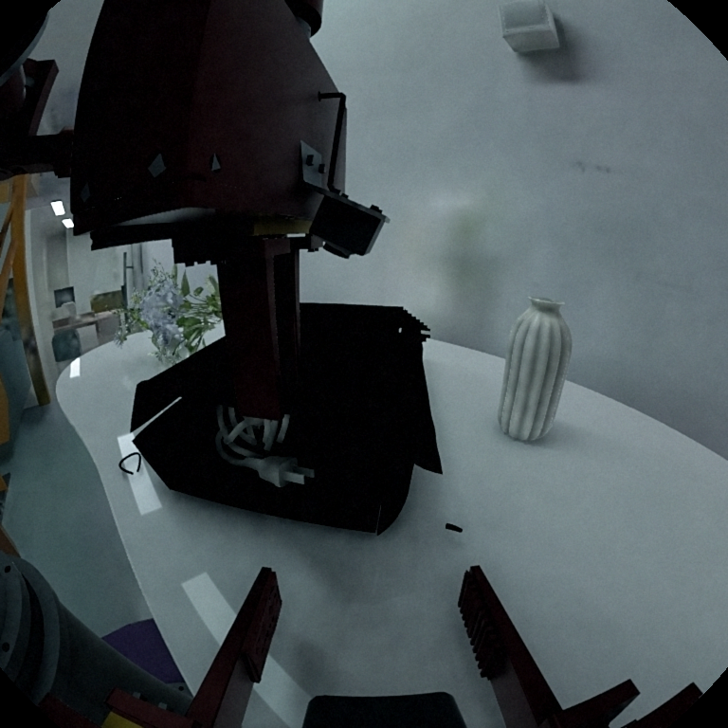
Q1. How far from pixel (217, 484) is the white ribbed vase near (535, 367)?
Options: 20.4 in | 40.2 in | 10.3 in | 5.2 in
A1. 10.3 in

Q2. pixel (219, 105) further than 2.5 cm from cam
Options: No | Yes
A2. Yes

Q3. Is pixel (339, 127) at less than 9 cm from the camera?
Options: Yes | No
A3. No

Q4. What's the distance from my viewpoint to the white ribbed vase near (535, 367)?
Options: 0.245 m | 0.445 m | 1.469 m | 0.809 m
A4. 0.245 m

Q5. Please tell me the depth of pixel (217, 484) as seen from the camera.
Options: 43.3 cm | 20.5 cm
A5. 20.5 cm

